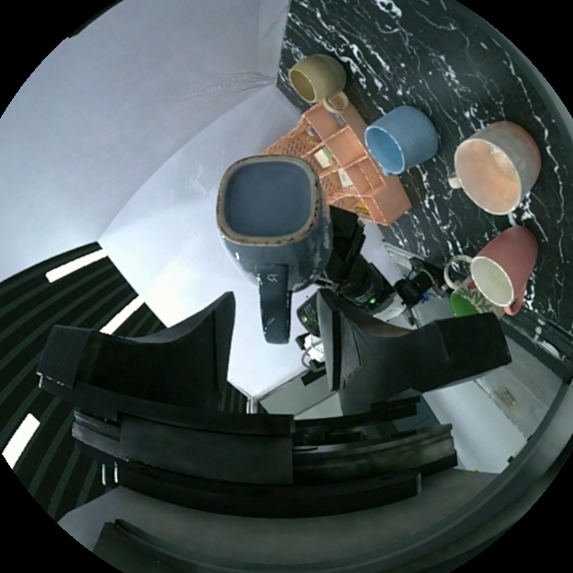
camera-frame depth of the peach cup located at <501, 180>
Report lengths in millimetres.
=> 173
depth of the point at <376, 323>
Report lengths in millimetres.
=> 85
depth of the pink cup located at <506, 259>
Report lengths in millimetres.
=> 185
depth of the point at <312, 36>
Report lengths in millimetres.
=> 249
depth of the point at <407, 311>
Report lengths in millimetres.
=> 1094
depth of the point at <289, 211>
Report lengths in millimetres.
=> 85
